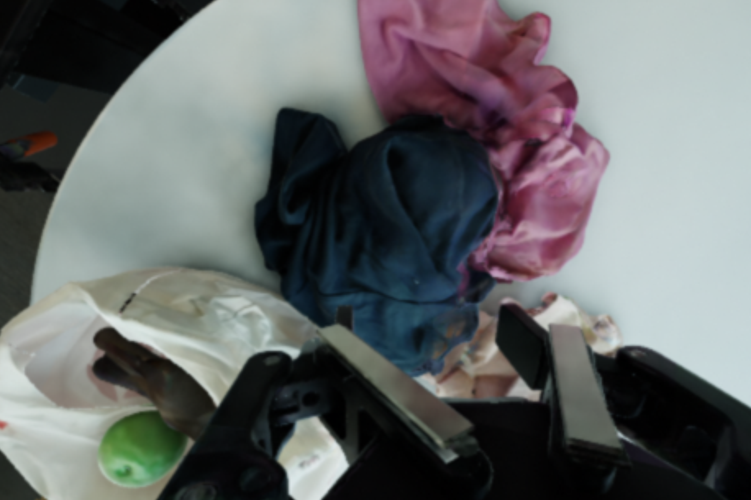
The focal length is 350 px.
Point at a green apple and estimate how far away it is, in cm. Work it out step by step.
Pixel: (136, 435)
Edges: (111, 425), (167, 474)
Apparent size = √((167 - 111)² + (474 - 425)²) = 74 px
Physical size ≈ 7.6 cm
Depth = focal length × physical size / apparent size = 350 × 7.6 / 74 = 35.9 cm
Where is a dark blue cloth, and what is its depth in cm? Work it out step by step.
Pixel: (333, 243)
Edges: (256, 237), (478, 247)
Apparent size = √((478 - 256)² + (247 - 237)²) = 222 px
Physical size ≈ 19.5 cm
Depth = focal length × physical size / apparent size = 350 × 19.5 / 222 = 30.7 cm
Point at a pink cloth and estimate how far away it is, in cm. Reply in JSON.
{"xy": [455, 58], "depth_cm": 28.3}
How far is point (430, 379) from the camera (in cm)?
39.3
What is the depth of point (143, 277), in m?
0.29
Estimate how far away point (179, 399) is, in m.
0.32
